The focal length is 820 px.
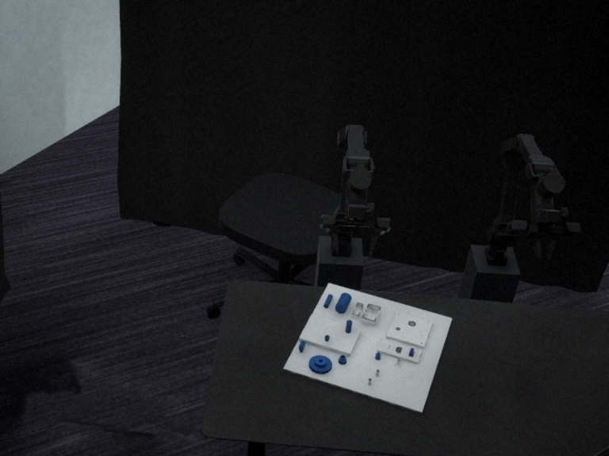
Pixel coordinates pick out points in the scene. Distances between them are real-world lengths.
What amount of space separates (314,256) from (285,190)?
41.3 cm

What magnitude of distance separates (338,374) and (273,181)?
135.2 cm

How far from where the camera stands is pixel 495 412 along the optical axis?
2144mm

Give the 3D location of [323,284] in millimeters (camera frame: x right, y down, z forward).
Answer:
(60, 182, 2641)

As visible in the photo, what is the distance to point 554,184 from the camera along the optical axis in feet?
7.017

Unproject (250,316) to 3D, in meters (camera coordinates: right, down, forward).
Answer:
(-0.154, 0.255, 2.372)

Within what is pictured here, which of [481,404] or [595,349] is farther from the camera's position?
[595,349]

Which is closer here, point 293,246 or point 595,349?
point 595,349

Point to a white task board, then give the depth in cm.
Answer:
[369, 329], 234.9 cm

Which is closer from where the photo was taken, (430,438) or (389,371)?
(430,438)

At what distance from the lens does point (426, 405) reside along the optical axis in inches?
84.56

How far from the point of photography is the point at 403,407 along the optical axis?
2.132m

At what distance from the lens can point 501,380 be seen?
88.06 inches

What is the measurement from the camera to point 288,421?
207.6cm

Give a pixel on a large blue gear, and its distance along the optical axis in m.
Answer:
(314,364), 2.214 m

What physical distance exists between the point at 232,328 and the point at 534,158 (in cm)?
96.1

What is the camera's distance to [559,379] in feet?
7.391

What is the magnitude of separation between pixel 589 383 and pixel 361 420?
65.4 cm

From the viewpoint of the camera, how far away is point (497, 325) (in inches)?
94.81
